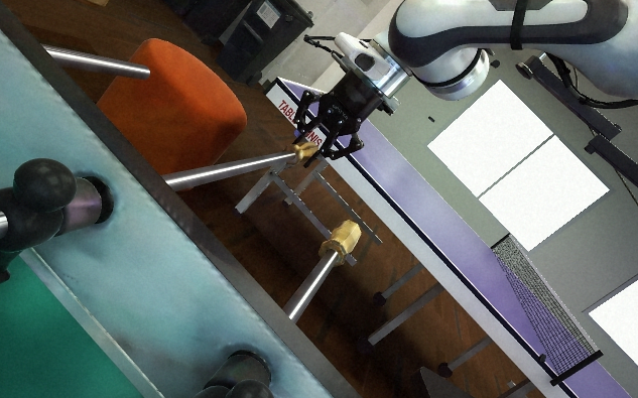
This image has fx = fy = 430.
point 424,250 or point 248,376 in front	Point 248,376.
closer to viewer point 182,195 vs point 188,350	Point 188,350.
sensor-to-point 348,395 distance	27.3 centimeters.
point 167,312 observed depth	27.9 centimeters.
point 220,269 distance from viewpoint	26.6 centimeters.
